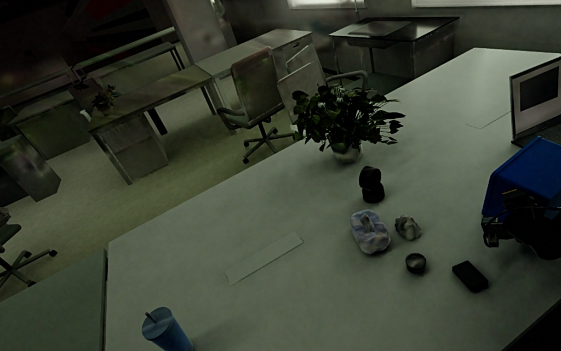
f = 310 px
the surface at (255, 274) depth estimate (m) = 1.082
dist the power bank at (474, 275) to the blue tall cup at (158, 332) (m) = 0.851
distance from the small black dish at (417, 261) to the green plant at (347, 147) (m) = 0.567
distance from the small black desk fan at (370, 184) to the surface at (44, 289) (m) = 1.437
the surface at (44, 289) z distance from camera (m) = 1.343
the surface at (255, 274) / the surface at (299, 99) distance (m) = 0.753
